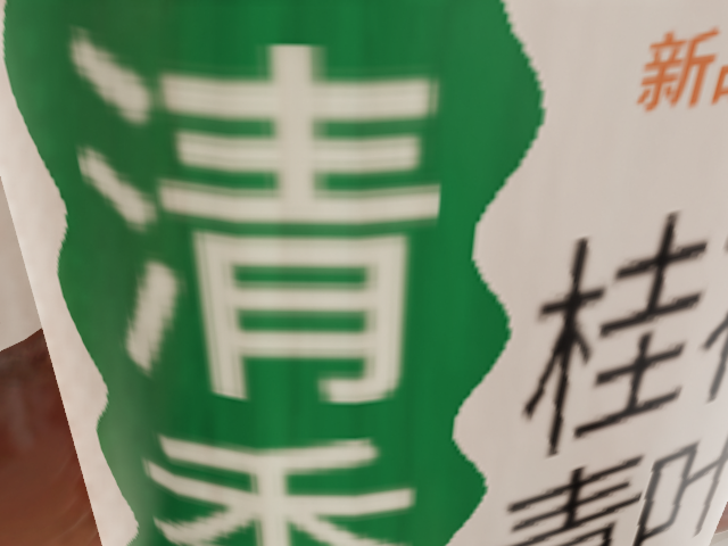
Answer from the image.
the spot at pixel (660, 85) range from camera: 34 mm.
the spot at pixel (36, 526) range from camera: 194 mm.
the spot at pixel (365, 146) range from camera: 31 mm.
